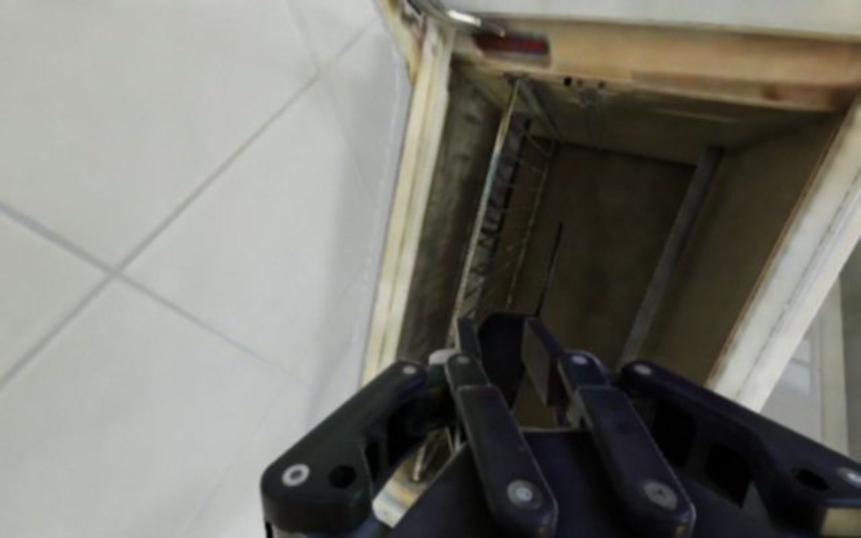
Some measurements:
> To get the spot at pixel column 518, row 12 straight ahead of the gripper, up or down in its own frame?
Up
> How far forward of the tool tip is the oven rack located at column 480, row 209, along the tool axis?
Roughly 0.033 metres
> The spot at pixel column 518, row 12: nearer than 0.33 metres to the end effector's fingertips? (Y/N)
Y
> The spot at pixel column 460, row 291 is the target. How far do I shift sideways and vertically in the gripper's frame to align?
Left: 0.015 metres; up: 0.011 metres
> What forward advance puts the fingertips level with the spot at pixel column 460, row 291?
Roughly 0.035 metres
